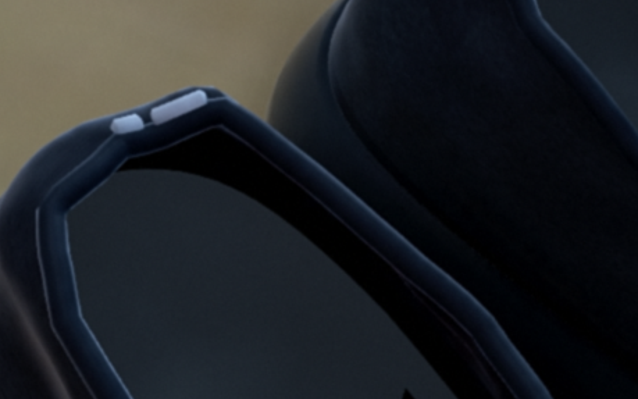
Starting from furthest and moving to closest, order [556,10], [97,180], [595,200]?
[556,10] > [595,200] > [97,180]

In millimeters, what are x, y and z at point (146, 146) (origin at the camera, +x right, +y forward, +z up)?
(-27, 244, 8)

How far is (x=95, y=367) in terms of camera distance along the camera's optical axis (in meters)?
0.220

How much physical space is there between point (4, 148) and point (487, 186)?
115mm

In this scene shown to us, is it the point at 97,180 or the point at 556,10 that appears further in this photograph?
the point at 556,10

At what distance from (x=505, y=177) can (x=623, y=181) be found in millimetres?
21

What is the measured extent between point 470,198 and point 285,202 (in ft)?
0.105

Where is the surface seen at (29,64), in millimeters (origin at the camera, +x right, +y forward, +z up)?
(-64, 346, 30)

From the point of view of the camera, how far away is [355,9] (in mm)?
291

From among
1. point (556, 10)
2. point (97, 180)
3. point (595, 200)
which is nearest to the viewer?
point (97, 180)

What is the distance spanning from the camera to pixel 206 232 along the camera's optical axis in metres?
0.281

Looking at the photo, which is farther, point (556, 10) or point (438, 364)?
point (556, 10)

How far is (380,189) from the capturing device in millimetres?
291

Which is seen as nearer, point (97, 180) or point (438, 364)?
point (97, 180)

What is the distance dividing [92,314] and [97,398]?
2.02 inches

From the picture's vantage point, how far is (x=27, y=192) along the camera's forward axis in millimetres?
238

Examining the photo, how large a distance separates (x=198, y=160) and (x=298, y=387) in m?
0.046

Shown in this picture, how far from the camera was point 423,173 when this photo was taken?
0.283 m

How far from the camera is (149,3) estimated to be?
358mm

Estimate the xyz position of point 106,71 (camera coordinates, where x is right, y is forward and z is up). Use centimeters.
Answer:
(-4.7, 34.6, 2.8)

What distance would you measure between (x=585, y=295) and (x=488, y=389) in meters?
0.024

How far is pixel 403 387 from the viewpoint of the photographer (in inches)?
10.48

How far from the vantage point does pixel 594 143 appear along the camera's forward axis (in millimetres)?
257
